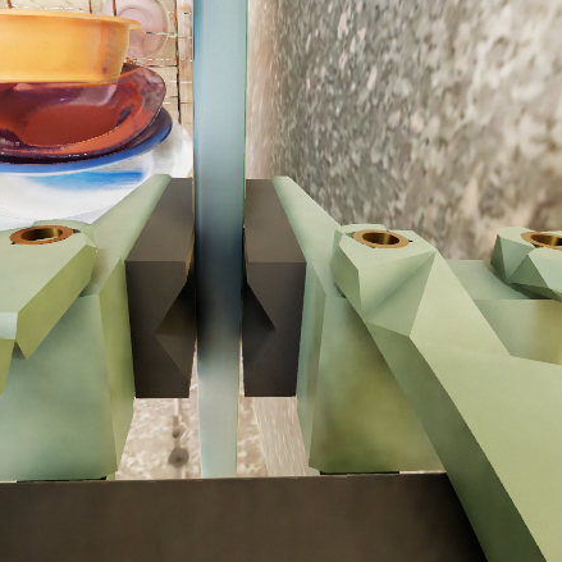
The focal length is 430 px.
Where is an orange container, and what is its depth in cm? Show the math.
Location: (49, 58)
Edges: (40, 10), (40, 82)
Size in the image = 82 - 10 = 72 px
Real size ≈ 5.8 cm
Distance = focal length · real size / size in the image = 430 · 5.8 / 72 = 34.6 cm
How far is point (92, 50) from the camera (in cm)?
35.7
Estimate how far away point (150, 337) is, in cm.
5.8
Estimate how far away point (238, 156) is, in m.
0.07
